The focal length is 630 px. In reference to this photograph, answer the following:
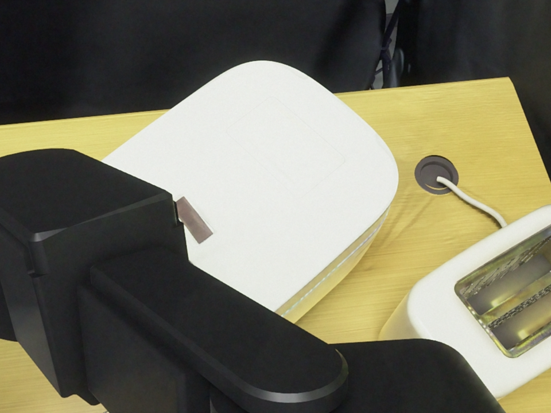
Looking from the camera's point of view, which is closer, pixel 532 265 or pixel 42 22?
pixel 532 265

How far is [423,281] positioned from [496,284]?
0.420 ft

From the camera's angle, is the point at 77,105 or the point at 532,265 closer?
the point at 532,265

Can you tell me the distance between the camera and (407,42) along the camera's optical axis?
1.270 metres

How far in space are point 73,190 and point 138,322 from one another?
11.3cm

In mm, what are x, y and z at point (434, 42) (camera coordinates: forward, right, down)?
(1187, 297, -306)

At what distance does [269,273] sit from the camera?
0.580 meters

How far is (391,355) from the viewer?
250 mm

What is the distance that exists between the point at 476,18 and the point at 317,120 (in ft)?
1.582

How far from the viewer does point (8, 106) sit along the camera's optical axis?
1240 mm

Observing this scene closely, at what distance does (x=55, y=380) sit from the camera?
1.062 ft

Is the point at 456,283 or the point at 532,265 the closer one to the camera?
the point at 456,283

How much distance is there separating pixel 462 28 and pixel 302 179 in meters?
0.580

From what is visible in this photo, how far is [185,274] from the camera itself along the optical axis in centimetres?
29.5

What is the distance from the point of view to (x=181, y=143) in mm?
639

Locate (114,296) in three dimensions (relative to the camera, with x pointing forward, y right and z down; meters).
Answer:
(0.286, -0.074, 0.041)

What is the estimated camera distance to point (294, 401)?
0.675 ft
